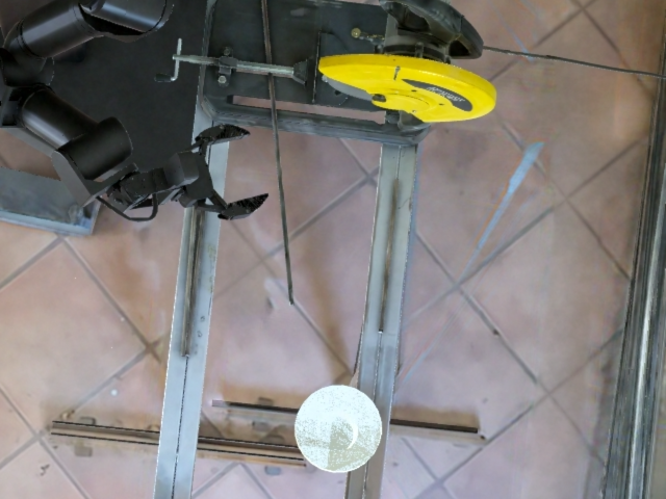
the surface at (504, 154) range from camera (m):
5.5
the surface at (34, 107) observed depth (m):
4.2
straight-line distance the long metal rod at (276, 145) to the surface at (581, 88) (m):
1.3
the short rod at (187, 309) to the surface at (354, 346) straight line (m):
1.0
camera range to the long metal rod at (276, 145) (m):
4.5
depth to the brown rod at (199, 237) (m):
4.5
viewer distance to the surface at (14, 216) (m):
5.4
